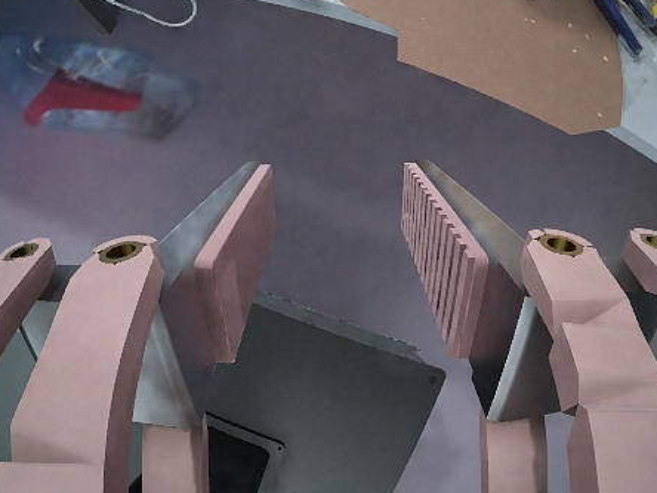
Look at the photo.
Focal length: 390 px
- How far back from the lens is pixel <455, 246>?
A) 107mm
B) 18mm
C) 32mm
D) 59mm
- D) 59mm
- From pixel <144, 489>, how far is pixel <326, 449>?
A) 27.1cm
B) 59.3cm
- B) 59.3cm
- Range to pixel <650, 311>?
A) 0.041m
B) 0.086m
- A) 0.041m
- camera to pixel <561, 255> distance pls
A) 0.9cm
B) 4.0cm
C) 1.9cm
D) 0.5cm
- B) 4.0cm
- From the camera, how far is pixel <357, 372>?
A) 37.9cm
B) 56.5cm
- B) 56.5cm
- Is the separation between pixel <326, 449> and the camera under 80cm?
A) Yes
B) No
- A) Yes
